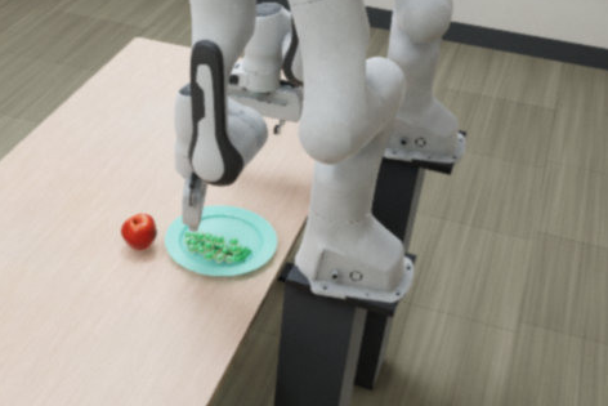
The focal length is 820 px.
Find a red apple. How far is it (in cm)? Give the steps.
Location: (138, 224)
Edge pixels: (139, 214), (139, 251)
Apparent span = 251 − 214 = 37 px
Physical span ≈ 7.8 cm
Distance = focal length × physical span ÷ apparent span = 820 × 7.8 ÷ 37 = 172.9 cm
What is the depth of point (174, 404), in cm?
143.7
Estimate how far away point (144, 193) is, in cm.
190.5
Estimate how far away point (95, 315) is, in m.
1.598
